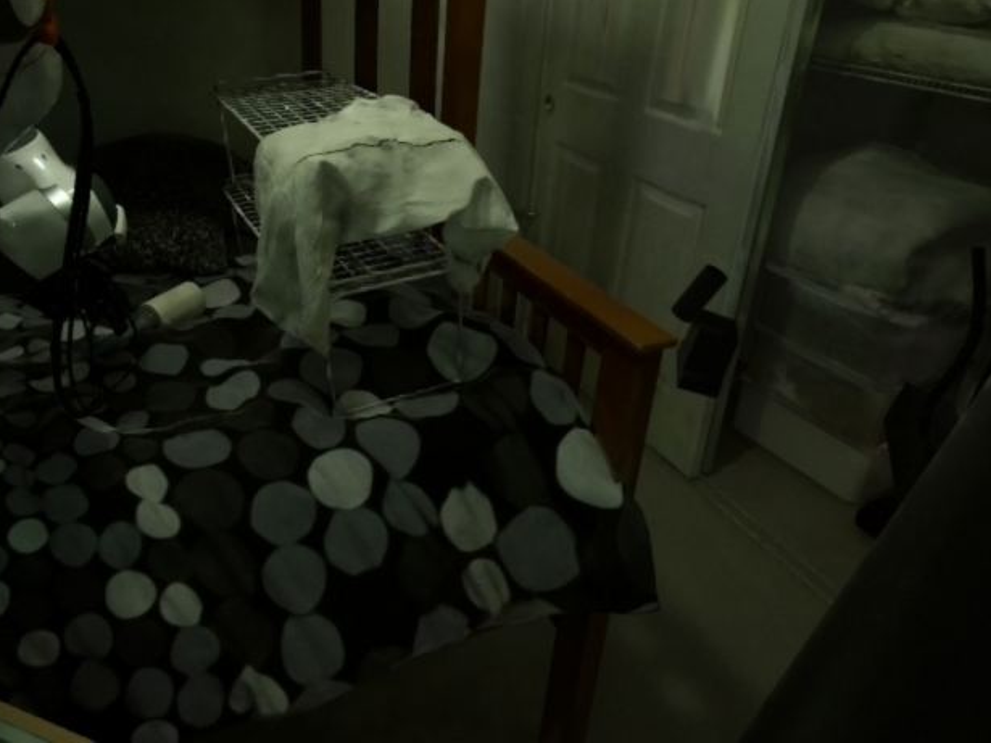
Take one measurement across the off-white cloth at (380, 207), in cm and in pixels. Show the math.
Real size: about 33.1 cm
Opposite edges: (257, 264), (483, 161)
Apparent size = sqrt((483 - 257)^2 + (264 - 161)^2) = 248 px
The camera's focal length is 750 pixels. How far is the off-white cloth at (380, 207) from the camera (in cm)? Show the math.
Distance = focal length * real size / apparent size = 750 * 33.1 / 248 = 100.1 cm
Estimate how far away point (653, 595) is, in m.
1.055
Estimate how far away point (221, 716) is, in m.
0.852
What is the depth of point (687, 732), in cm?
145.4
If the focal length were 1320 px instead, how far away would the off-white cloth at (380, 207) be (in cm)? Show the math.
Distance = focal length * real size / apparent size = 1320 * 33.1 / 248 = 176.2 cm
